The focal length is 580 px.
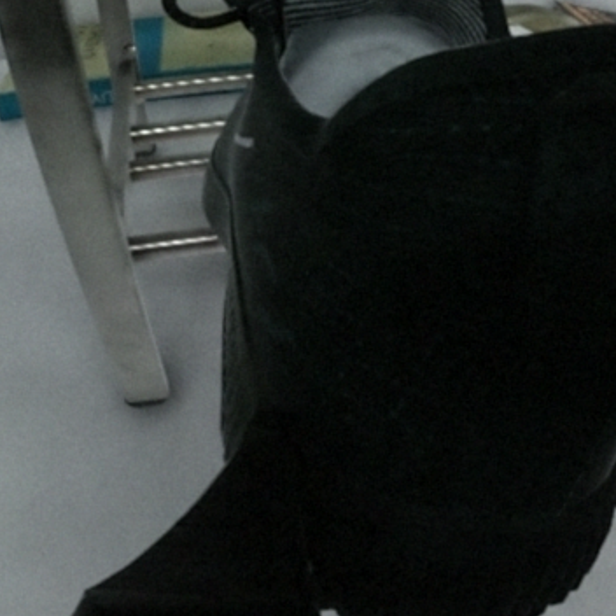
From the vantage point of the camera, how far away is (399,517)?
0.086 m

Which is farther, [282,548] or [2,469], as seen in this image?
[2,469]

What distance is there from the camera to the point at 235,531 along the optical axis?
62mm

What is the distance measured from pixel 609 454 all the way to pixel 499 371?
2.8 cm

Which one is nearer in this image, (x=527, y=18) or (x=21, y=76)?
(x=21, y=76)

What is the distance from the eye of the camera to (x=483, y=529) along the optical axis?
0.266 feet

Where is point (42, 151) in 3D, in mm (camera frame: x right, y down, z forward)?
(-79, -46, 156)

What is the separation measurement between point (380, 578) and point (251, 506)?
35 millimetres

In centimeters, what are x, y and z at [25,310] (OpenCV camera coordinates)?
(-15.7, 0.3, 29.7)

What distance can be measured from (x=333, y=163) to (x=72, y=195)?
11.4cm

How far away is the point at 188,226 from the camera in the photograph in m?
0.351

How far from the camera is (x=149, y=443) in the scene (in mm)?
248

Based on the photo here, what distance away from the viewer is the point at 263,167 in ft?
0.401

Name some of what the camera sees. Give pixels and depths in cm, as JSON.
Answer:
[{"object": "black shoe", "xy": [459, 181], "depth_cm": 7.8}]

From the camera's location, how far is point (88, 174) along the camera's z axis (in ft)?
0.544

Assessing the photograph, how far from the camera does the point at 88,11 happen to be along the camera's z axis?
0.541 m

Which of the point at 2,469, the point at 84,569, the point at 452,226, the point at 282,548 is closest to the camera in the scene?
the point at 282,548
